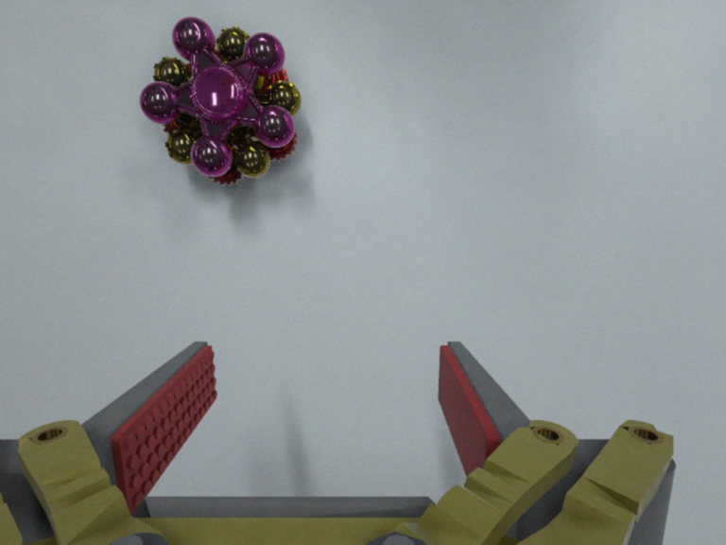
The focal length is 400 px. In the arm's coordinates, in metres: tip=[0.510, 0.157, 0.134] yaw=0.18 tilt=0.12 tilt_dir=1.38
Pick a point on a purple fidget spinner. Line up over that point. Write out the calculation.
Purple fidget spinner: pixel (230, 98)
Spot straight below the gripper: (335, 317)
Offset right in the picture ≈ -0.048 m
Offset up in the picture ≈ 0.114 m
Picture right, in the arm's axes = (cos(yaw), sin(yaw)) = (cos(0.18), sin(0.18)) = (0.984, 0.179)
Picture up, in the arm's axes = (-sin(yaw), cos(yaw)) = (-0.179, 0.984)
Move = offset right × picture right + offset up × picture up = -0.048 × (0.984, 0.179) + 0.114 × (-0.179, 0.984) = (-0.068, 0.104) m
Target = tip + move = (0.510, 0.157) + (-0.068, 0.104) = (0.442, 0.261) m
Distance to move = √((-0.068)² + 0.104²) = 0.124 m
Lined up already (within 0.02 m)? 0.124 ≥ 0.02, so no
